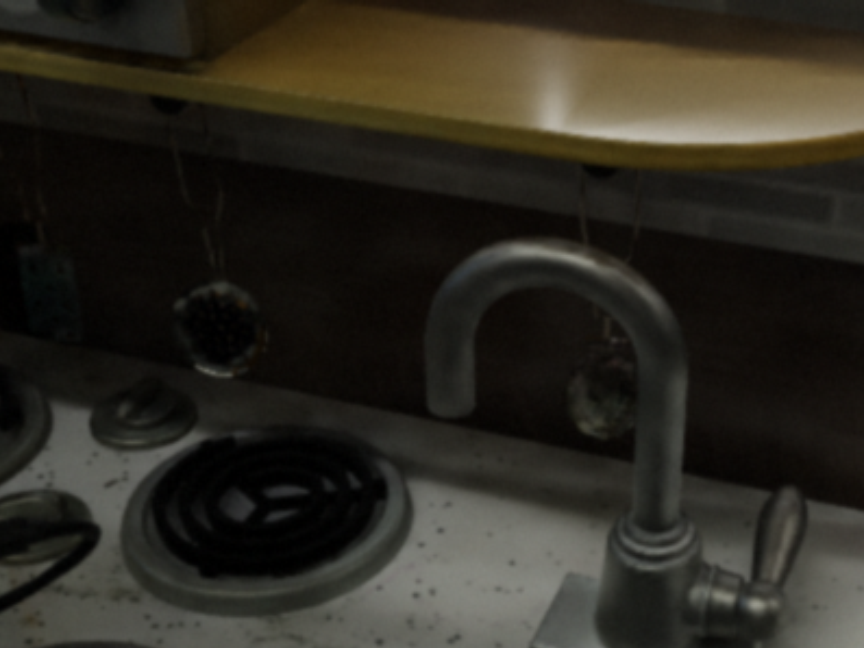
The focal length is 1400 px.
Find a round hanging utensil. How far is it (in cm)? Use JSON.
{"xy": [238, 362], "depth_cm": 67.0}
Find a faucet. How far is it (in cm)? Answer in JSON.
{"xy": [477, 281], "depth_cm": 49.9}
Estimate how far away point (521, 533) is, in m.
0.667
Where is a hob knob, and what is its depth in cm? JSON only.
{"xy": [140, 405], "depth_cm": 71.6}
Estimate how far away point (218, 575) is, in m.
0.629
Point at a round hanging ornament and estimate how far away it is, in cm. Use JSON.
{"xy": [612, 403], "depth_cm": 63.2}
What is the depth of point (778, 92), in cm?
47.6
